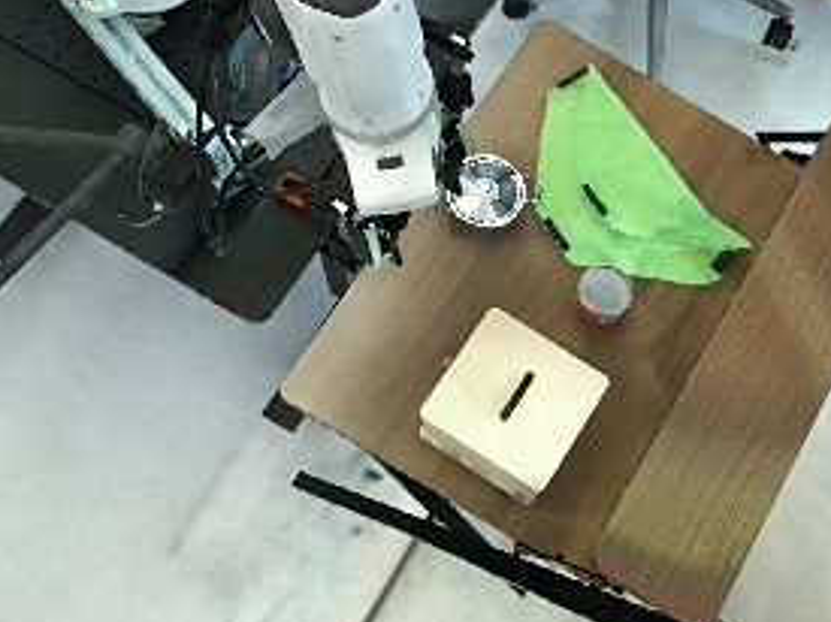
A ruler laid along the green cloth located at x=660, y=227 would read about 28.4 centimetres.
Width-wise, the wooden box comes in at 17.5 centimetres.
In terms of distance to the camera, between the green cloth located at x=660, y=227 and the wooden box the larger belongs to the green cloth.
